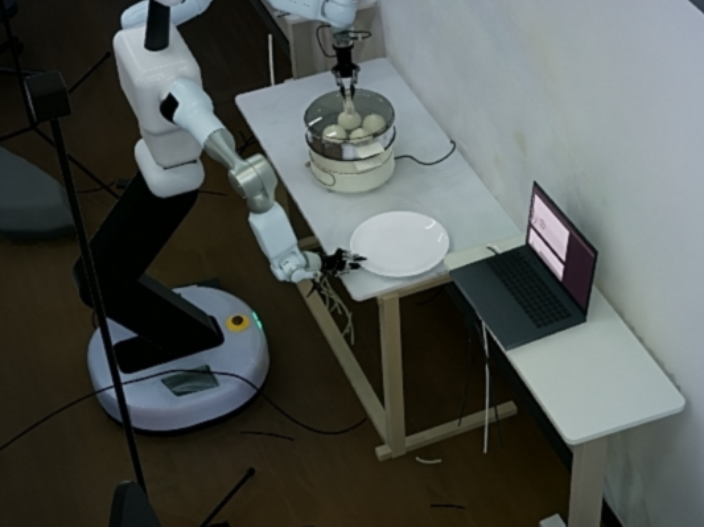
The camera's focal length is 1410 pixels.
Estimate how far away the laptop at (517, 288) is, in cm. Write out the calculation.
True size ≈ 36.8 cm
Edge pixels: (483, 319), (581, 232)
Size in the image = √((581 − 483)² + (319 − 232)²) = 131 px
Distance from the camera = focal length × true size ÷ size in the image = 1410 × 36.8 ÷ 131 = 396.1 cm
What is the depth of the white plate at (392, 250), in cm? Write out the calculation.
True size ≈ 30.9 cm
Edge pixels: (350, 244), (448, 244)
Size in the image = 448 − 350 = 98 px
Distance from the camera = focal length × true size ÷ size in the image = 1410 × 30.9 ÷ 98 = 444.6 cm
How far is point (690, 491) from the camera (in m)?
3.912
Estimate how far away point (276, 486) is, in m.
4.713
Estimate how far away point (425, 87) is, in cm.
498.9
